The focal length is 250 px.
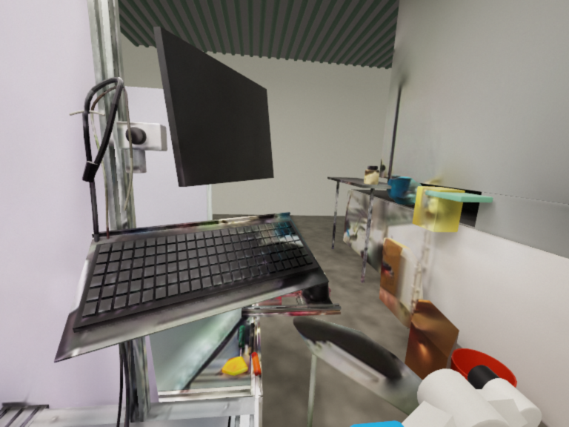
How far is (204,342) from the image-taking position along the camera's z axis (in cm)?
78.0

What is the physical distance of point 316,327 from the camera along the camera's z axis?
99.6 cm

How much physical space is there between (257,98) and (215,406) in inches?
28.41

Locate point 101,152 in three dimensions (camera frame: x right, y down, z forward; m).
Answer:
(-0.232, -0.077, 0.319)

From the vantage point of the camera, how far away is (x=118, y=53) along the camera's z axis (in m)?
0.40

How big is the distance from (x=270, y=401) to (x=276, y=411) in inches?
2.72

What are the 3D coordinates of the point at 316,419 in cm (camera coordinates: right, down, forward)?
(16.6, 106.1, 130.4)

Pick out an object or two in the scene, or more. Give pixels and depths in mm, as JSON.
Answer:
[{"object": "keyboard", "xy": [166, 265], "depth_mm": 386}]

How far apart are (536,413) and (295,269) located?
0.33 meters

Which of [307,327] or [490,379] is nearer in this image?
[490,379]

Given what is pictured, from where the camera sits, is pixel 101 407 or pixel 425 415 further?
pixel 101 407

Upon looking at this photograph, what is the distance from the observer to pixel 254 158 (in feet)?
2.06

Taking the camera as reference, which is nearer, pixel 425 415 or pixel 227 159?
pixel 425 415

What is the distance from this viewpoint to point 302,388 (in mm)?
1475

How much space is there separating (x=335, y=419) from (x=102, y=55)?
1689mm

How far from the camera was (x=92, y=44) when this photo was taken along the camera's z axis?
37.7 cm

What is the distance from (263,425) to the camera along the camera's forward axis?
126.4cm

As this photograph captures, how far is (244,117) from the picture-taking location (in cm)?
58.4
